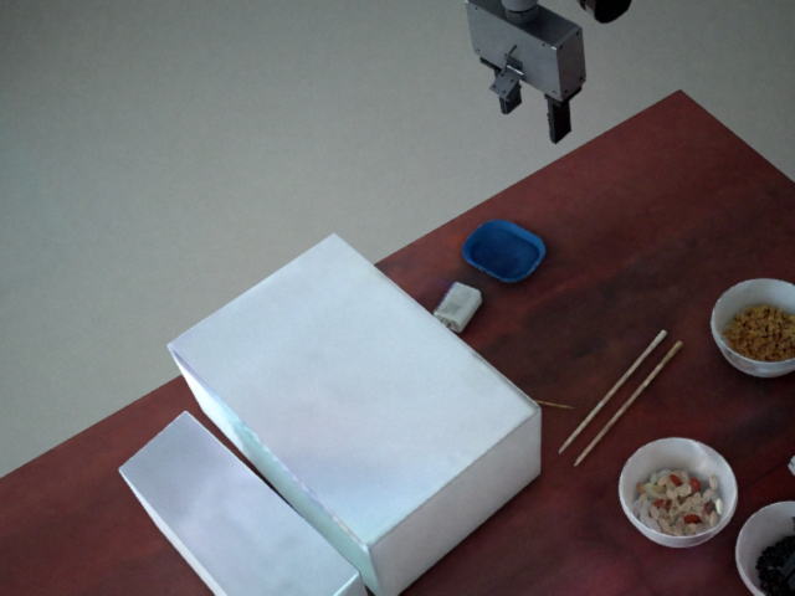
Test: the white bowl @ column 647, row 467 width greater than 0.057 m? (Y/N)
Y
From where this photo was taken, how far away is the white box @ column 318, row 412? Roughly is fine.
1.4 m
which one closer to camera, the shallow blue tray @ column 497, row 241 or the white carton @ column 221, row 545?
The white carton
